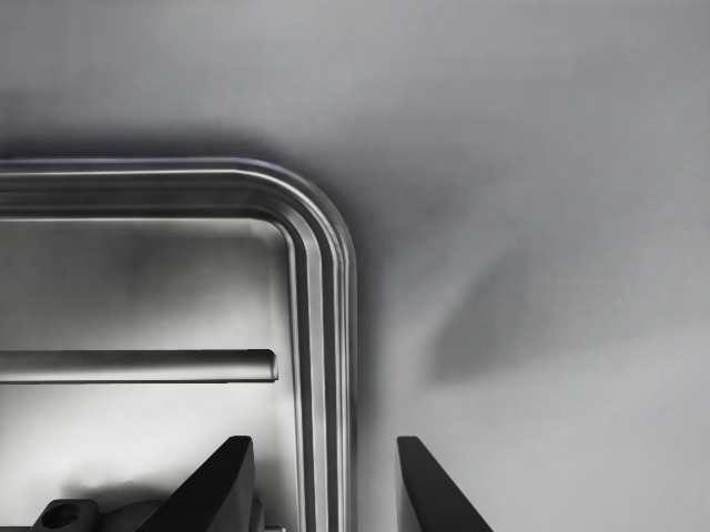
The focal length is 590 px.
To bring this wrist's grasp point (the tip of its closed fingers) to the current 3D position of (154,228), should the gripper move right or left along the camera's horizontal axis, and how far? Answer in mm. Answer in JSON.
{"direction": "left", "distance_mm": 34}

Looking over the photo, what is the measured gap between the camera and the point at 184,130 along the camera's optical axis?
11.3 cm

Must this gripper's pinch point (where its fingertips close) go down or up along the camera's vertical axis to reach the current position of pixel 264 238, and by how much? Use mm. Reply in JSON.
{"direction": "up", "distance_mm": 43}

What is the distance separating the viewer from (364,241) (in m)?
0.120

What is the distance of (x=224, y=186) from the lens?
0.345 ft

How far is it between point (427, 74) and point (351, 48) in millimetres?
15

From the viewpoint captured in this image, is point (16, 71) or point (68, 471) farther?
point (68, 471)

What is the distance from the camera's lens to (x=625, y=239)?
0.393 ft

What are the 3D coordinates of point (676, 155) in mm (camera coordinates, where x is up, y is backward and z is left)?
(21, -115, -62)

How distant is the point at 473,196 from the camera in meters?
0.117

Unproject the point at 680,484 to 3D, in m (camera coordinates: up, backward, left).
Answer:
(-0.051, -0.138, -0.076)

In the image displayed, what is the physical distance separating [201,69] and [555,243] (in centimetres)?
7.6

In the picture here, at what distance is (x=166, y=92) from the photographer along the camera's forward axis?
0.111 metres

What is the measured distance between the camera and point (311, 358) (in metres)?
0.118

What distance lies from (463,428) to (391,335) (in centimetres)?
2.8

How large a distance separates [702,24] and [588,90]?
2.2 cm

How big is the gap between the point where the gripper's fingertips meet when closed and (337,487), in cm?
0.8

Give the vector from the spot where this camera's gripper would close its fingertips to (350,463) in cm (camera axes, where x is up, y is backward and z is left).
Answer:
(-0.2, -0.1, -0.5)

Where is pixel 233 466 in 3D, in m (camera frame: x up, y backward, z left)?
(-0.034, -0.102, 0.021)

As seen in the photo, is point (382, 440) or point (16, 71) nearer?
point (16, 71)

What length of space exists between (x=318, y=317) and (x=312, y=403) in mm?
19

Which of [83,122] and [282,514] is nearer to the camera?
[83,122]

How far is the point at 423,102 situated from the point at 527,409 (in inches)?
2.77

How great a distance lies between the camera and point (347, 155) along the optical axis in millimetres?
115

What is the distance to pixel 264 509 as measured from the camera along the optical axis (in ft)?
0.450
